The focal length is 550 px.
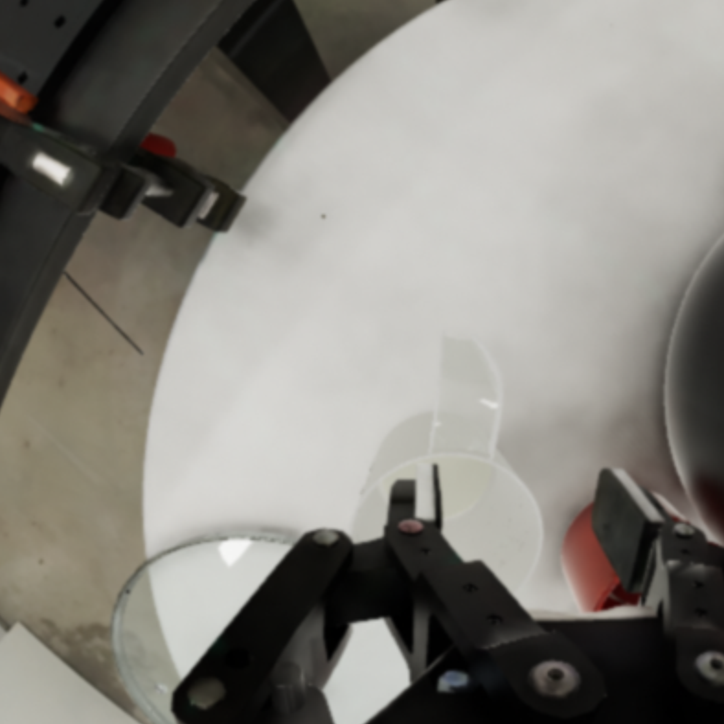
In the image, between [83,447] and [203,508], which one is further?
[83,447]

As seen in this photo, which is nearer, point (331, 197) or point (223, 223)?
point (223, 223)

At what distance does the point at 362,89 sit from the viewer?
26.4 cm

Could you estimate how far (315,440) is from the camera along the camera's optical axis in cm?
30.1

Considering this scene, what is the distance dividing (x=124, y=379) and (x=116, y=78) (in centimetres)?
99.6

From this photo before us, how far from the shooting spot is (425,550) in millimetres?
109

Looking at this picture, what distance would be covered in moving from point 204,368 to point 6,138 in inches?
6.93

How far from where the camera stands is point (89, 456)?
1.120 m

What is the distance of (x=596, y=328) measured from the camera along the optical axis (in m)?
0.278

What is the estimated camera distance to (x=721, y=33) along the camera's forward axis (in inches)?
9.33

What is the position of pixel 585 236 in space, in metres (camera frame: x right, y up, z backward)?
(0.115, 0.069, -0.269)

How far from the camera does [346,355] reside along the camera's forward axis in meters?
0.291

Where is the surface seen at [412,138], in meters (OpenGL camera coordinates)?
(0.024, 0.115, -0.267)

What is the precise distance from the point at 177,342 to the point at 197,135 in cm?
83.0

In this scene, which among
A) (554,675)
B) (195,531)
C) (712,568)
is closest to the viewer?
(554,675)

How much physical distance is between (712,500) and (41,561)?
57.48 inches

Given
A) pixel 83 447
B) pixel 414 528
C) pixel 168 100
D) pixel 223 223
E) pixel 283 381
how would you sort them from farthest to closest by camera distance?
pixel 83 447
pixel 283 381
pixel 223 223
pixel 168 100
pixel 414 528

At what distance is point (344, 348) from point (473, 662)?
22.5cm

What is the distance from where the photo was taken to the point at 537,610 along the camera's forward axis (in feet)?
0.293

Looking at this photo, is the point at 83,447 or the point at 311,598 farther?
the point at 83,447

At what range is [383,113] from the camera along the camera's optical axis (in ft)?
0.871

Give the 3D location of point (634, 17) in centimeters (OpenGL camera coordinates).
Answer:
(14.5, 19.8, -24.2)

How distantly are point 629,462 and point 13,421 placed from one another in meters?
1.282
